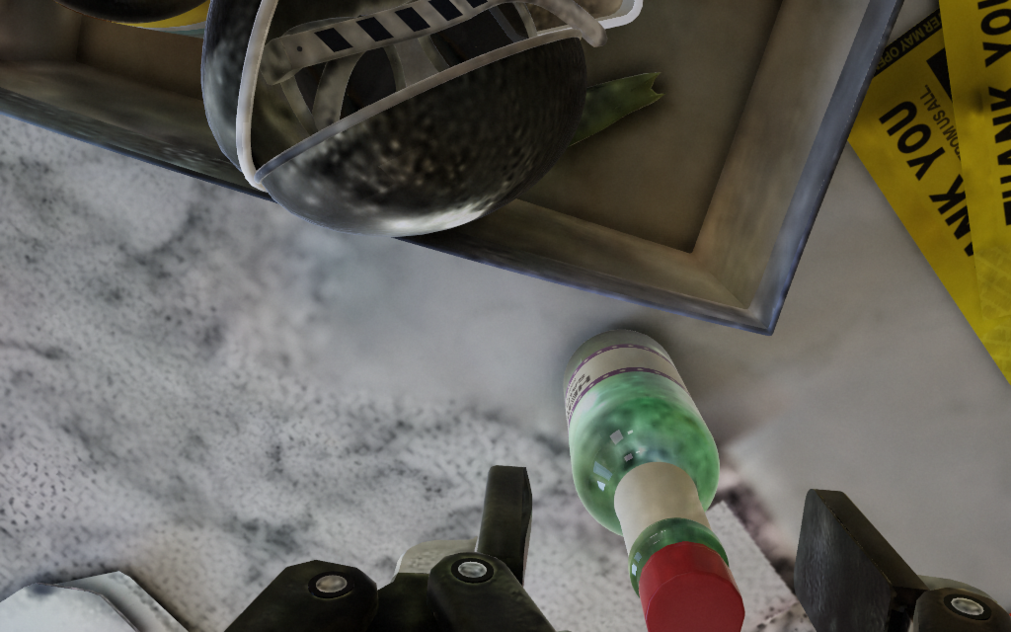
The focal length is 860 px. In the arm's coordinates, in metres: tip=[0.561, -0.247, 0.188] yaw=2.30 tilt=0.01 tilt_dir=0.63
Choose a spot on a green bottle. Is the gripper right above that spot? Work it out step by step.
Green bottle: pixel (617, 454)
Spot straight below the gripper: (589, 292)
Error right in the picture ≈ 0.005 m
Error up in the picture ≈ -0.027 m
Picture right, in the arm's axes = (cos(yaw), sin(yaw)) = (cos(2.30), sin(2.30)) = (-0.666, 0.746)
Picture up, in the arm's axes = (-sin(yaw), cos(yaw)) = (-0.746, -0.666)
Move = error right × picture right + error up × picture up = 0.005 × (-0.666, 0.746) + (-0.027) × (-0.746, -0.666) = (0.017, 0.022) m
Goal = tip + move = (0.561, -0.247) + (0.017, 0.022) = (0.578, -0.225) m
Distance to move = √(0.017² + 0.022²) = 0.028 m
Lined up (within 0.02 m)? 0.028 ≥ 0.02, so no
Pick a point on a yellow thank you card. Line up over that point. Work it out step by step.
Yellow thank you card: pixel (894, 125)
Spot straight below the gripper: (589, 292)
Error right in the picture ≈ 0.114 m
Error up in the picture ≈ 0.078 m
Picture right, in the arm's axes = (cos(yaw), sin(yaw)) = (cos(2.30), sin(2.30)) = (-0.666, 0.746)
Picture up, in the arm's axes = (-sin(yaw), cos(yaw)) = (-0.746, -0.666)
Move = error right × picture right + error up × picture up = 0.114 × (-0.666, 0.746) + 0.078 × (-0.746, -0.666) = (-0.134, 0.033) m
Goal = tip + move = (0.561, -0.247) + (-0.134, 0.033) = (0.427, -0.214) m
Distance to move = √((-0.134)² + 0.033²) = 0.138 m
Already lined up (within 0.02 m)? 0.138 ≥ 0.02, so no
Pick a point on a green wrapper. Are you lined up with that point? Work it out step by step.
Green wrapper: pixel (613, 102)
Spot straight below the gripper: (589, 292)
Error right in the picture ≈ 0.002 m
Error up in the picture ≈ 0.079 m
Picture right, in the arm's axes = (cos(yaw), sin(yaw)) = (cos(2.30), sin(2.30)) = (-0.666, 0.746)
Picture up, in the arm's axes = (-sin(yaw), cos(yaw)) = (-0.746, -0.666)
Move = error right × picture right + error up × picture up = 0.002 × (-0.666, 0.746) + 0.079 × (-0.746, -0.666) = (-0.060, -0.051) m
Goal = tip + move = (0.561, -0.247) + (-0.060, -0.051) = (0.501, -0.298) m
Distance to move = √((-0.060)² + (-0.051)²) = 0.079 m
Lined up (within 0.02 m)? 0.079 ≥ 0.02, so no
